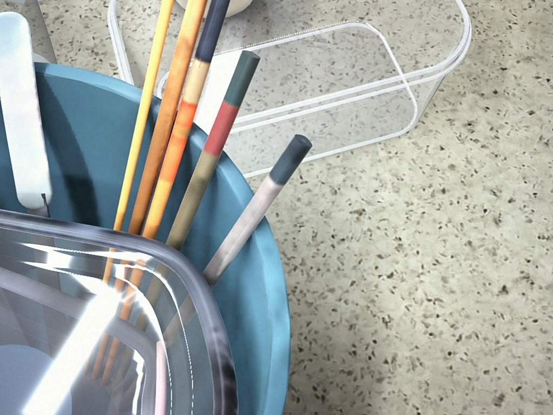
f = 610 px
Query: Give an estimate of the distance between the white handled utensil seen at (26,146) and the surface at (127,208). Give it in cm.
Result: 6.5
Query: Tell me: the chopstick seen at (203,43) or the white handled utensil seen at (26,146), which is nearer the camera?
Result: chopstick
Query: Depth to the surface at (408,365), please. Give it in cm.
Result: 33.5
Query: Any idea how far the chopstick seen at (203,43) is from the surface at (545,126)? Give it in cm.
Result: 25.8
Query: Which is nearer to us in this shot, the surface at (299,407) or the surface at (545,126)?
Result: surface at (299,407)
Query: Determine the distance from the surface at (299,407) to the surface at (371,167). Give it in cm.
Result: 15.4
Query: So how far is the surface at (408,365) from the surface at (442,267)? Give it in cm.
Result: 6.2
